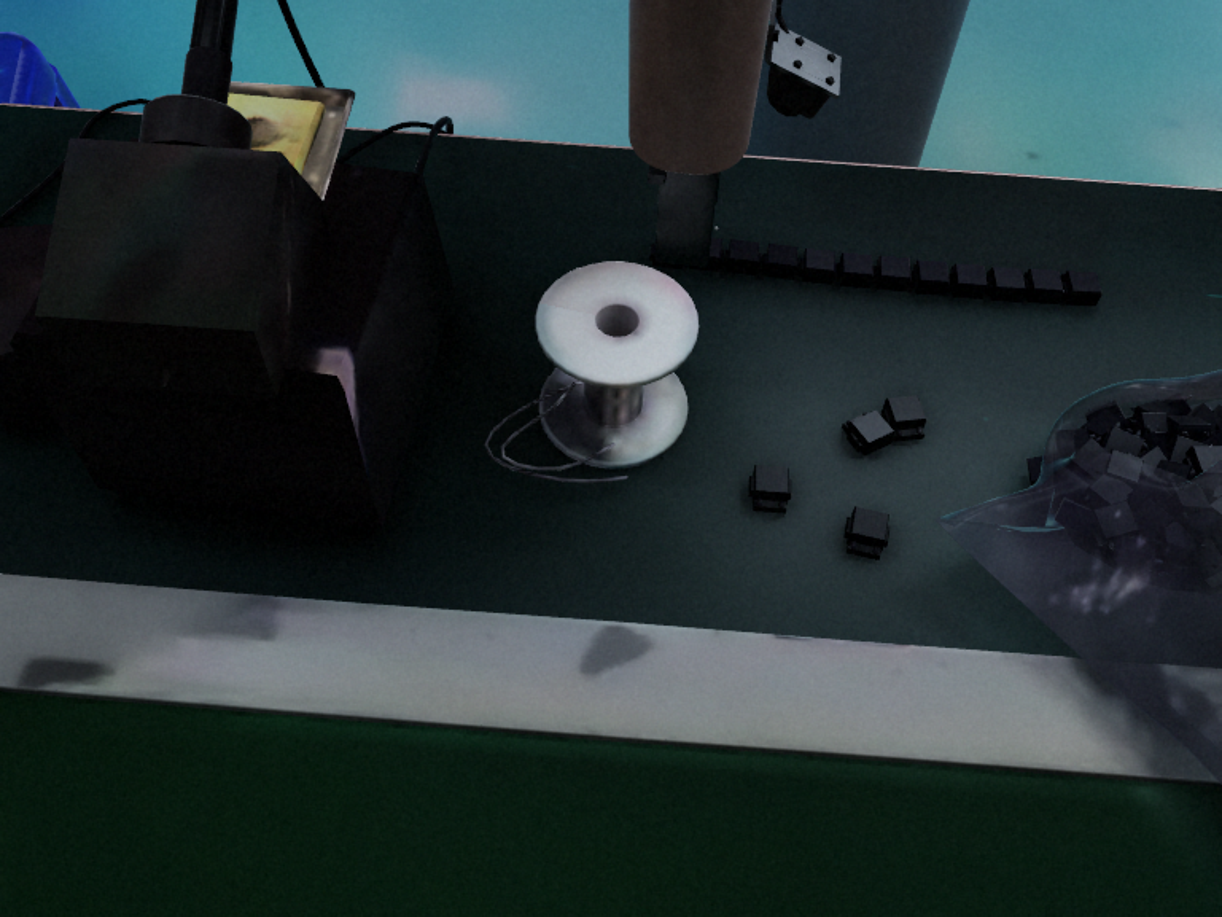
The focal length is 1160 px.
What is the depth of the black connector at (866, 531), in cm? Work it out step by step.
Physical size ≈ 2.1 cm
Endpoints: (861, 557), (871, 510)
Size in the image = √((871 - 861)² + (557 - 510)²) = 48 px
Depth = focal length × physical size / size in the image = 1160 × 2.1 / 48 = 50.8 cm
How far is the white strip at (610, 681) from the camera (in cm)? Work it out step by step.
Physical size ≈ 5.0 cm
Endpoints: (606, 740), (615, 620)
Size in the image = √((615 - 606)² + (740 - 620)²) = 120 px
Depth = focal length × physical size / size in the image = 1160 × 5.0 / 120 = 48.3 cm
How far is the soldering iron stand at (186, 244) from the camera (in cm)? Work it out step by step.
Physical size ≈ 10.3 cm
Endpoints: (158, 389), (215, 100)
Size in the image = √((215 - 158)² + (389 - 100)²) = 295 px
Depth = focal length × physical size / size in the image = 1160 × 10.3 / 295 = 40.5 cm
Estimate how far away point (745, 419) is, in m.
0.545
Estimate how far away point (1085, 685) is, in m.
0.465
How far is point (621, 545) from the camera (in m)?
0.504
